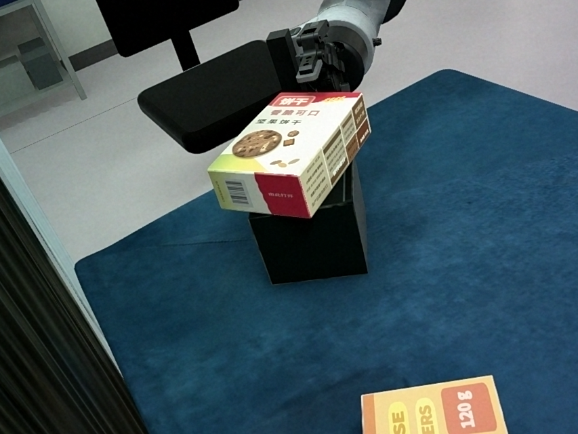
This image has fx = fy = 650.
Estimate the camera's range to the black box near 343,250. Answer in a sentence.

The black box near 343,250 has a depth from the camera of 62.1 cm.

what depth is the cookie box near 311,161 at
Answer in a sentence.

The range from the camera to the cookie box near 311,161 is 57.1 cm.

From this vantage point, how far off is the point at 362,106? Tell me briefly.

The depth of the point at 362,106 is 65.2 cm.

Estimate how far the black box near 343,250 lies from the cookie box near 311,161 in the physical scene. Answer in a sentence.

The segment joining the cookie box near 311,161 and the black box near 343,250 has a length of 10.1 cm.

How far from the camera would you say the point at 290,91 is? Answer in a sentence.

Measured from the camera, the point at 290,91 is 83.1 cm away.

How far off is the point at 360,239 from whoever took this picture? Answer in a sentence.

The distance from the camera to the point at 360,239 comes out to 61.0 cm.

